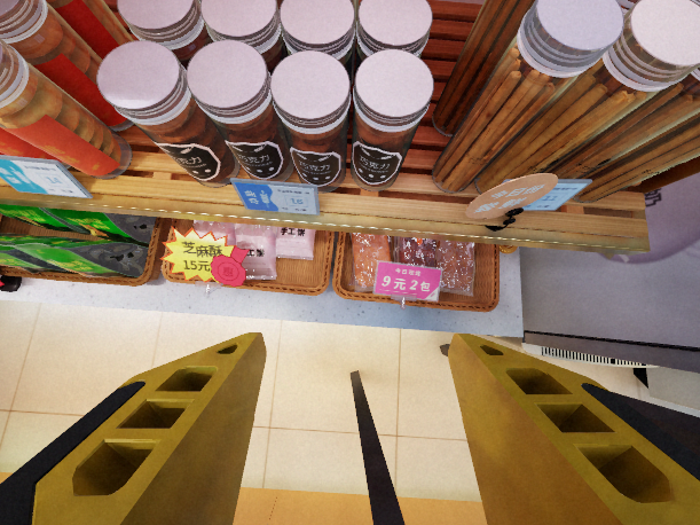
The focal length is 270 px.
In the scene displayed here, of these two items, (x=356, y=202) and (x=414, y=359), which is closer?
(x=356, y=202)

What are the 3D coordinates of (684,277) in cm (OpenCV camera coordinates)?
(68.4, 3.1, 56.0)

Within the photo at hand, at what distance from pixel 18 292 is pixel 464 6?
1.147 meters

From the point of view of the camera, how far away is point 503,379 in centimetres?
7.1

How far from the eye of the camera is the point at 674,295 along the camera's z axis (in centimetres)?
57.5

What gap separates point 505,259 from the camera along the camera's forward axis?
72.8 cm

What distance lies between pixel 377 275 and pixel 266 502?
1.084 metres

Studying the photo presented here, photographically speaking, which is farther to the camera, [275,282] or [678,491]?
[275,282]

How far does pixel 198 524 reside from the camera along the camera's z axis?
60mm

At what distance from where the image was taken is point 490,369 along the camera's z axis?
7.5cm

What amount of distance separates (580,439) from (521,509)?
0.025 metres

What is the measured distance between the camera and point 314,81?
0.720 ft

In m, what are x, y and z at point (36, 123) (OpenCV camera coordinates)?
(-0.296, -0.132, 0.250)

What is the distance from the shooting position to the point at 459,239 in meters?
0.382

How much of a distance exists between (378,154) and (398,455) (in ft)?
4.681

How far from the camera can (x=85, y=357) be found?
1291 millimetres

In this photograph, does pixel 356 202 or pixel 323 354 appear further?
pixel 323 354
